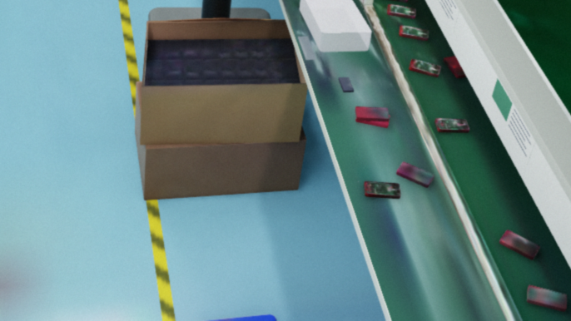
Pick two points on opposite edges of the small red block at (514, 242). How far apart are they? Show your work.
True span: about 11.8 cm
Edge pixels: (502, 236), (536, 253)
Apparent span = sqrt((536 - 502)^2 + (253 - 236)^2) = 38 px
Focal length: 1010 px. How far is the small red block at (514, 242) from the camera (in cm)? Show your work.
Distance = focal length * true span / apparent span = 1010 * 11.8 / 38 = 313.6 cm
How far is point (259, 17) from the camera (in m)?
4.852
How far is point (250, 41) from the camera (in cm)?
427.0
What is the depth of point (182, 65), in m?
4.085
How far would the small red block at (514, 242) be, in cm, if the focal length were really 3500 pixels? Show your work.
Distance = focal length * true span / apparent span = 3500 * 11.8 / 38 = 1086.8 cm
